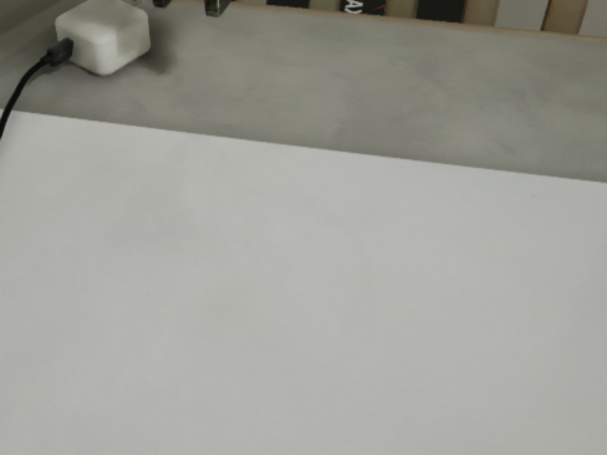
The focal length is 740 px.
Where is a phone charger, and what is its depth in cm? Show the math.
Position in the image: (108, 21)
Opposite edges: (72, 51), (146, 12)
Size in the image = √((146 − 72)² + (51 − 12)²) = 84 px
True size ≈ 5.2 cm
Distance from the camera = focal length × true size ÷ size in the image = 740 × 5.2 ÷ 84 = 45.8 cm
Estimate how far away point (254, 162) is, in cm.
38.2
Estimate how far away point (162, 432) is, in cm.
27.3
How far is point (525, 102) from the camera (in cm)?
42.0
